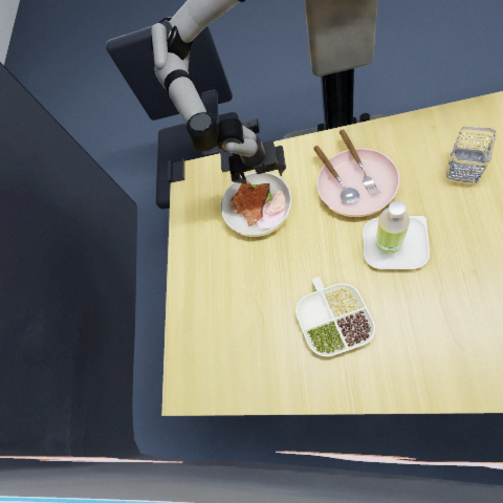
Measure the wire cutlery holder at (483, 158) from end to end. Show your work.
True span ≈ 13.1 cm
Endpoints: (464, 183), (478, 127)
Apparent span = √((478 − 464)² + (183 − 127)²) = 58 px
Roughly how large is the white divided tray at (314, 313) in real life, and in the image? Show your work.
True span ≈ 18.2 cm
Endpoints: (317, 276), (347, 349)
Apparent span = √((347 − 317)² + (349 − 276)²) = 79 px
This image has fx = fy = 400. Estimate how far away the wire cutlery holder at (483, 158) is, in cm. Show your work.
Distance from the camera = focal length × true span ÷ apparent span = 400 × 13.1 ÷ 58 = 90.3 cm
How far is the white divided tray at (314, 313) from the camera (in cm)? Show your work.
Distance from the camera = focal length × true span ÷ apparent span = 400 × 18.2 ÷ 79 = 92.2 cm
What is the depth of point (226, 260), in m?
1.109
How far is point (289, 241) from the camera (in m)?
1.072
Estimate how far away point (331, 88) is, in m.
1.390
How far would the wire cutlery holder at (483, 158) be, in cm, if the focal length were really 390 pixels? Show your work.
Distance from the camera = focal length × true span ÷ apparent span = 390 × 13.1 ÷ 58 = 88.1 cm
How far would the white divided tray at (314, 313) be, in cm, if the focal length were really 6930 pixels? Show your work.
Distance from the camera = focal length × true span ÷ apparent span = 6930 × 18.2 ÷ 79 = 1596.5 cm
